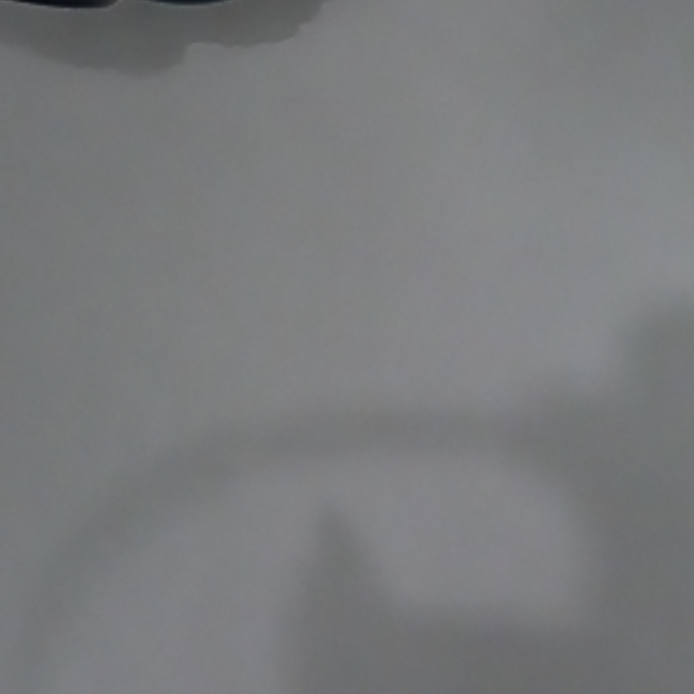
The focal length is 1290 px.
The distance from the camera to the point at (548, 473) exceeds that to the point at (647, 46) by thirty-six millimetres.
Along the camera's viewing axis, the point at (222, 238) is two hundred sixty-five millimetres out.
Looking through the camera, the point at (625, 431) is about two hundred forty millimetres away.
The distance between the lens and the point at (508, 326) is two hundred forty-four millimetres.
